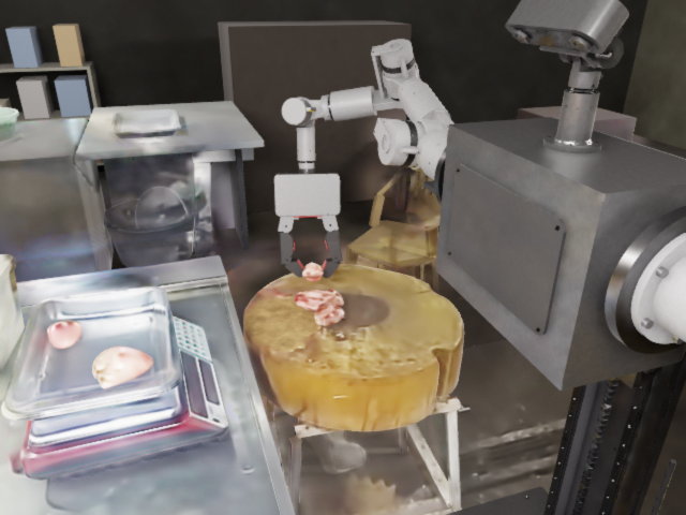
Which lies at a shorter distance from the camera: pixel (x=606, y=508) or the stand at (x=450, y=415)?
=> pixel (x=606, y=508)
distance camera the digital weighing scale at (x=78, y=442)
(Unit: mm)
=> 840 millimetres
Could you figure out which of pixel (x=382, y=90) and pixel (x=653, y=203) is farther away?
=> pixel (x=382, y=90)
